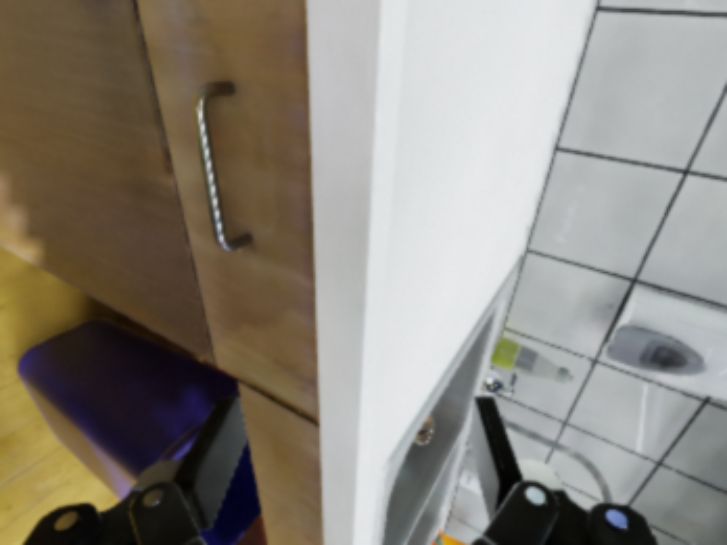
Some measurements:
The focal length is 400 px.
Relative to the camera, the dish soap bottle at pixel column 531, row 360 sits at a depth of 31.7 inches.
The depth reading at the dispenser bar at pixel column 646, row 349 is 25.2 inches.
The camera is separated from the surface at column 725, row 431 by 28.3 inches.
